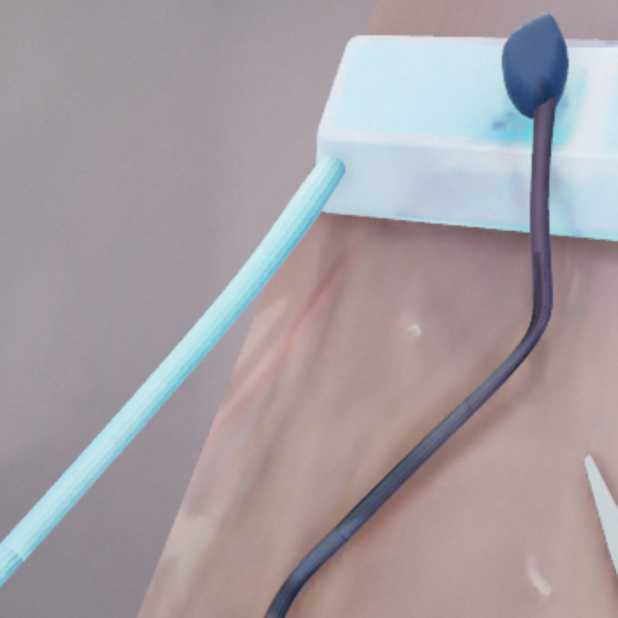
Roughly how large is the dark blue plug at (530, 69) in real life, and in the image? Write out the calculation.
Physical size ≈ 1.9 cm
Endpoints: (503, 83), (566, 52)
Size in pixels = √((566 - 503)² + (83 - 52)²) = 70 px
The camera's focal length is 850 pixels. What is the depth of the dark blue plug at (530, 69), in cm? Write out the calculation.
Distance = focal length × physical size / size in pixels = 850 × 1.9 / 70 = 23.1 cm
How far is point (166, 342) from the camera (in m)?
1.229
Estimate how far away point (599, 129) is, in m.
0.245
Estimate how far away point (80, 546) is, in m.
1.096
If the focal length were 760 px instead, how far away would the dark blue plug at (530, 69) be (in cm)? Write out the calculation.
Distance = focal length × physical size / size in pixels = 760 × 1.9 / 70 = 20.6 cm
